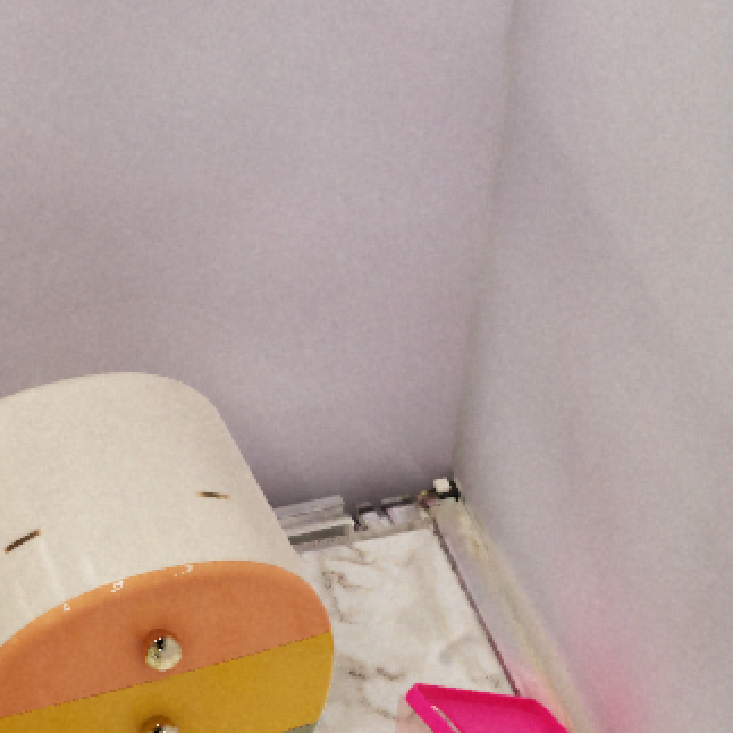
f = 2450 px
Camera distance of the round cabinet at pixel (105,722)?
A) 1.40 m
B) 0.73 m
A) 1.40 m

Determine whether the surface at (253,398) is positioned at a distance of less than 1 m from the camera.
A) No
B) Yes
A) No

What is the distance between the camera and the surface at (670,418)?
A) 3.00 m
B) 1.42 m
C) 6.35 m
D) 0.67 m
B) 1.42 m

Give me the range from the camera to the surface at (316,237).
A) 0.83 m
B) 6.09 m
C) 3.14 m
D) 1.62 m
D) 1.62 m

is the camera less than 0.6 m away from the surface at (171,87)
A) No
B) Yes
A) No

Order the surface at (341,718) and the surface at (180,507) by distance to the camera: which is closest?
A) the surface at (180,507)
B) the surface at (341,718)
A) the surface at (180,507)

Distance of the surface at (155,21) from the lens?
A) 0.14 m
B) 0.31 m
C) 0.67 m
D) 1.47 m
D) 1.47 m

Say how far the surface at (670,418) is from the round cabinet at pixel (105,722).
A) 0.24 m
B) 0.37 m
B) 0.37 m

